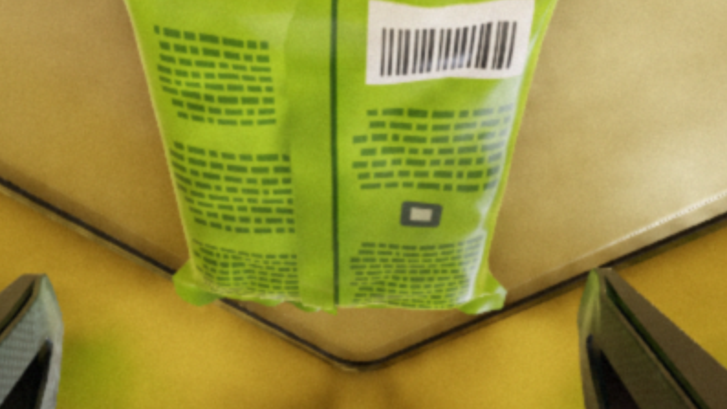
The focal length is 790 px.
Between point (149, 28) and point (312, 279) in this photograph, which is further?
point (312, 279)

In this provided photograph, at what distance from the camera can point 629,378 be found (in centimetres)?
12.1

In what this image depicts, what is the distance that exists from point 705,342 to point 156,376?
13.8cm

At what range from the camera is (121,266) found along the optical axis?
217mm

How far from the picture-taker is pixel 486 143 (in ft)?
0.482

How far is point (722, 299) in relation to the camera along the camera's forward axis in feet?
0.626

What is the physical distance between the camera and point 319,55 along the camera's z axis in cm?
12.8

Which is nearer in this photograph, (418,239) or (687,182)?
(418,239)

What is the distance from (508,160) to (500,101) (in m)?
0.018

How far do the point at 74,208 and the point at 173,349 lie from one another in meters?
0.047

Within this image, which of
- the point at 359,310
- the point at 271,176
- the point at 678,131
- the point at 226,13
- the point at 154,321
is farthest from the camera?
the point at 359,310

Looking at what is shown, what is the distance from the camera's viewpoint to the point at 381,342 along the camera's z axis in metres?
0.252

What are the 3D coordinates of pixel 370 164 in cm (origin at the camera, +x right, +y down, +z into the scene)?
(0.1, -0.8, 14.9)

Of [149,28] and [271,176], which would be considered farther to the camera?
[271,176]

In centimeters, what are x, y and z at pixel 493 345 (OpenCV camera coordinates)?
(3.8, 4.1, 23.4)

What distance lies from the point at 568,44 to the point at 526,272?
79 millimetres

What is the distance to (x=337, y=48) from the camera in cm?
12.8

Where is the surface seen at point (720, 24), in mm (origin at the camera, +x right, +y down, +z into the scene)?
(68, -34, 154)

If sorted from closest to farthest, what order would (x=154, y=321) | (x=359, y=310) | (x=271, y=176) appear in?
(x=271, y=176), (x=154, y=321), (x=359, y=310)

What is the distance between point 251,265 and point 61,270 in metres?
0.059

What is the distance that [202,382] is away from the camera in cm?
22.1

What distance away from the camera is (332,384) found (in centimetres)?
25.9

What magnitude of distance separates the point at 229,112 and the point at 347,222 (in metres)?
0.037
